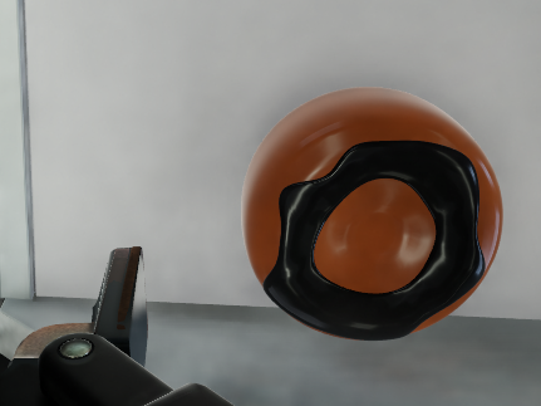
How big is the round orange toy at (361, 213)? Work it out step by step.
Real span ~ 5.8 cm
Edge pixels: (241, 213), (503, 213)
Span in pixels = 503 - 241 = 262 px
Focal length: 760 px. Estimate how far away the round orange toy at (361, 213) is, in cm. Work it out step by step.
Distance from the camera = focal length * real span / span in pixels = 760 * 5.8 / 262 = 16.8 cm
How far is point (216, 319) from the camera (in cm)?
21.2
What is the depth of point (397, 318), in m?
0.175
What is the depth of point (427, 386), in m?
0.196
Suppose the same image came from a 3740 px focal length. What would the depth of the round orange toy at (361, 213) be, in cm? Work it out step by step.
Distance from the camera = focal length * real span / span in pixels = 3740 * 5.8 / 262 = 82.8 cm
